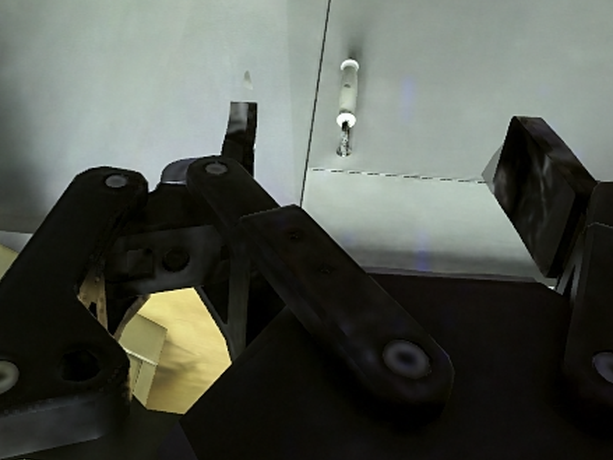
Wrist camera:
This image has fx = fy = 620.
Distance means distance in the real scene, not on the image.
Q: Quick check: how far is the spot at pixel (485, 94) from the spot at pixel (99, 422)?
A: approximately 68.2 centimeters
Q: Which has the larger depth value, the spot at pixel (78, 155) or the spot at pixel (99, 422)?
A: the spot at pixel (78, 155)
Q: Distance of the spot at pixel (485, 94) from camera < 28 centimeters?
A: no
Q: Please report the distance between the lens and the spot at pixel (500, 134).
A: approximately 65.6 centimeters
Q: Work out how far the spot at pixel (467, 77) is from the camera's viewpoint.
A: approximately 71.6 centimeters
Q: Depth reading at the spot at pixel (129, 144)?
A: approximately 63.9 centimeters
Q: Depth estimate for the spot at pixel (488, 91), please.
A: approximately 70.0 centimeters
